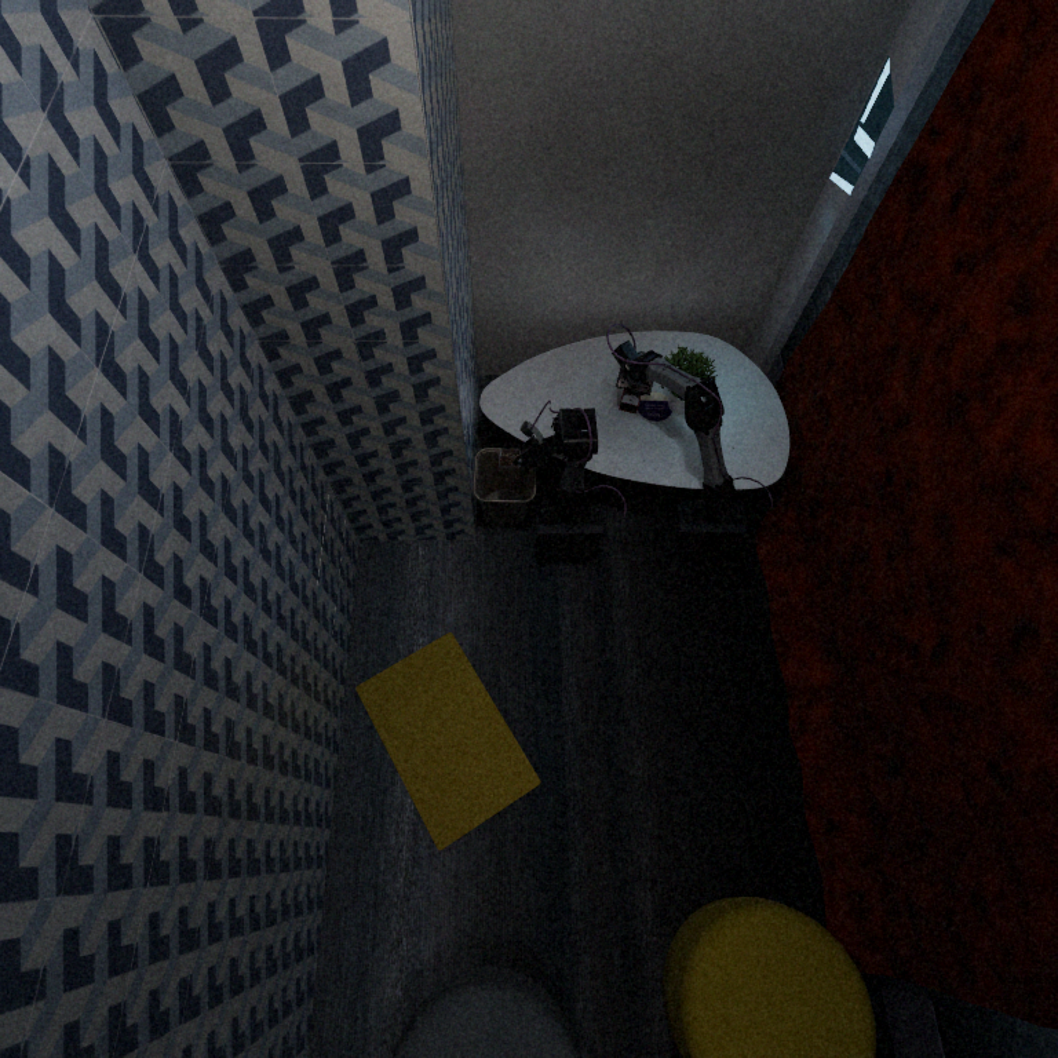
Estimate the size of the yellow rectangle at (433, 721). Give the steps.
True size ≈ 56.4 cm
Endpoints: (398, 662), (490, 816)
Apparent size = sqrt((490 - 398)^2 + (816 - 662)^2) = 179 px
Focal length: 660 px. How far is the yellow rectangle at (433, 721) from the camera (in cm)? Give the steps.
Distance from the camera = focal length * true size / apparent size = 660 * 56.4 / 179 = 208.0 cm
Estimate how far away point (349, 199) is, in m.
1.134
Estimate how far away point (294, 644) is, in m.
1.663
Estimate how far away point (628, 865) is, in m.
1.952
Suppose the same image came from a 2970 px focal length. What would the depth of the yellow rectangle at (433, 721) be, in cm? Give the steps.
Distance from the camera = focal length * true size / apparent size = 2970 * 56.4 / 179 = 935.8 cm
